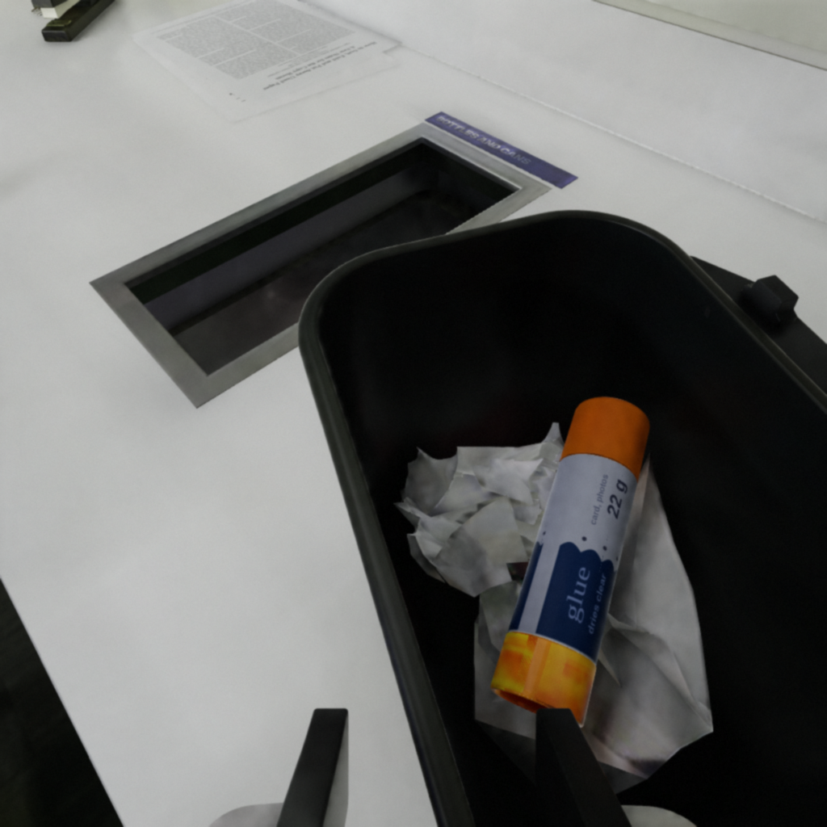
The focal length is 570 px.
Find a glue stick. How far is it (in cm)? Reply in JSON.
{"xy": [571, 541], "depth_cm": 17.3}
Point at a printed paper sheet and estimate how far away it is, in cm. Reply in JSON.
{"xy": [221, 39], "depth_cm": 70.2}
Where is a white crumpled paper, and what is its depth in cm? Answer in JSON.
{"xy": [509, 488], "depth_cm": 22.3}
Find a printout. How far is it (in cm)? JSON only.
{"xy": [232, 100], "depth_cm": 60.7}
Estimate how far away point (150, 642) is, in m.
0.274
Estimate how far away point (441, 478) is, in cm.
22.7
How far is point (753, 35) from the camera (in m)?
0.443
